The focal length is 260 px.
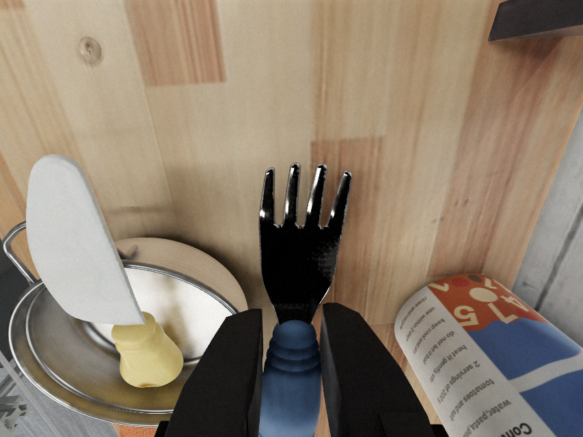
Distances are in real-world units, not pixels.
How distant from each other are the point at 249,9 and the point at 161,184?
7.0 cm

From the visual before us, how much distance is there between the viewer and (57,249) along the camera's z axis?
0.237 ft

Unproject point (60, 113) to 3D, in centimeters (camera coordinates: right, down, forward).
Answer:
(-8.5, -3.9, 9.0)

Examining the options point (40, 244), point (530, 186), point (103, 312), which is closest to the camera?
point (40, 244)

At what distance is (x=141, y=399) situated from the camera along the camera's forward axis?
0.424ft

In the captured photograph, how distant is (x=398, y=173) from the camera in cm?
11.4

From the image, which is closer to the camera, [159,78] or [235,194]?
[159,78]

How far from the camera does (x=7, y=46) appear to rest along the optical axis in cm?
8.1

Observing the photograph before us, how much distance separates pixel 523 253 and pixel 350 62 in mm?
128

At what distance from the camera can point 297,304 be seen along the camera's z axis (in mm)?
85

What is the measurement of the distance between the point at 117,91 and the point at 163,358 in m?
0.11

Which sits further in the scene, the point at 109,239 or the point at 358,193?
the point at 358,193

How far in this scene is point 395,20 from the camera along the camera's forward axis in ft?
0.30

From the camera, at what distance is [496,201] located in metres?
0.12

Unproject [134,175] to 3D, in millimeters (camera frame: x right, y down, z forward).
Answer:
(-64, -18, 103)

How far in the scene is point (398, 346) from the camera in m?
0.16
